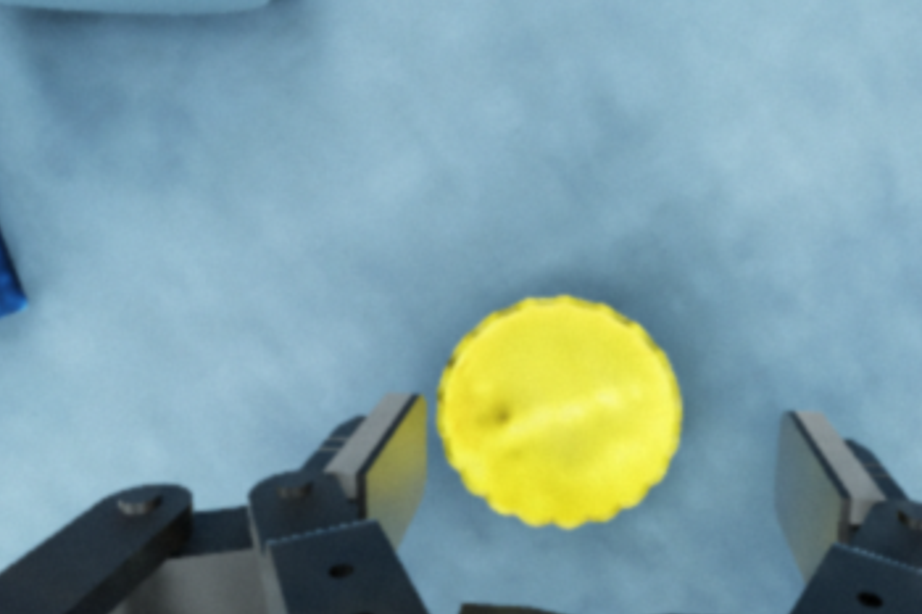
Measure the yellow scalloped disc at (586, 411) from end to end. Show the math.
Physical size ~ 4.9 cm
Opposite edges: (437, 411), (681, 411)
Apparent size = 681 - 437 = 244 px
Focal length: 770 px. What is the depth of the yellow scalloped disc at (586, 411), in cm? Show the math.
Depth = focal length * physical size / apparent size = 770 * 4.9 / 244 = 15.5 cm
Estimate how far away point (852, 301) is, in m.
0.166
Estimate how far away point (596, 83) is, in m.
0.158
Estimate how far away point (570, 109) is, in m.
0.159
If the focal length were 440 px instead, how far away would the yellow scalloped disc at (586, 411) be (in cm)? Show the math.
Depth = focal length * physical size / apparent size = 440 * 4.9 / 244 = 8.8 cm
